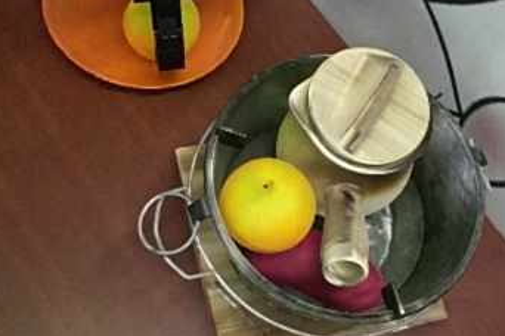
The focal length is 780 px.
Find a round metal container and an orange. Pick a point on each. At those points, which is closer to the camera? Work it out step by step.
Round metal container: pixel (437, 246), depth ≈ 66.6 cm
Orange: pixel (279, 192), depth ≈ 57.8 cm
Depths: 57.8 < 66.6
Answer: orange
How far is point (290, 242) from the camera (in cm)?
58.5
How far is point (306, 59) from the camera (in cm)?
65.7
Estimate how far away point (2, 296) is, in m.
0.666
